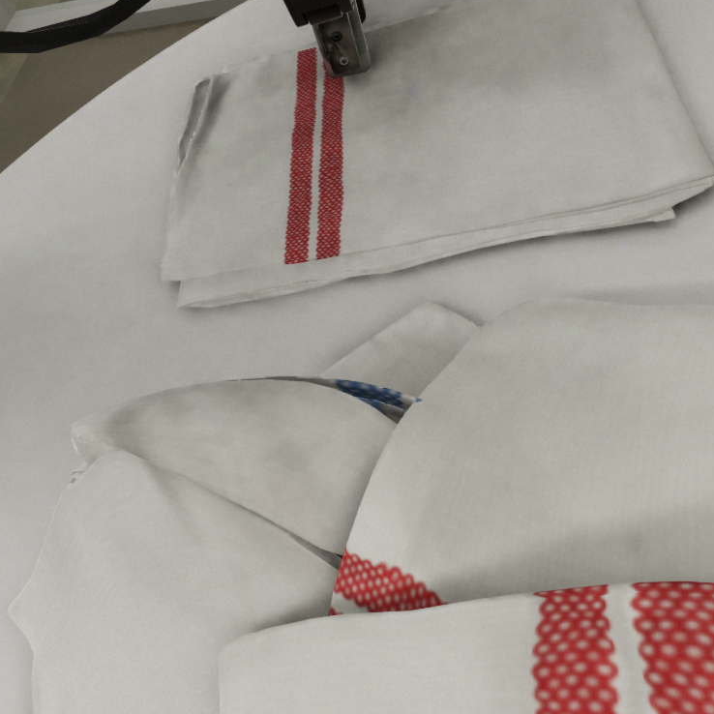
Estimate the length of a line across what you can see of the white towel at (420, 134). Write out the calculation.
Physical size ≈ 22.4 cm
Opposite edges: (171, 183), (675, 84)
Apparent size = sqrt((675 - 171)^2 + (183 - 84)^2) = 514 px
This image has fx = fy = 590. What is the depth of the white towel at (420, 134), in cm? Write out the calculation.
Distance from the camera = focal length * physical size / apparent size = 590 * 22.4 / 514 = 25.7 cm
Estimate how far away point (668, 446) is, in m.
0.11
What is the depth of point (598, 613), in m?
0.08
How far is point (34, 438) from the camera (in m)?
0.26
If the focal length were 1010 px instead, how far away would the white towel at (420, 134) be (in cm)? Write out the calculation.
Distance from the camera = focal length * physical size / apparent size = 1010 * 22.4 / 514 = 44.0 cm
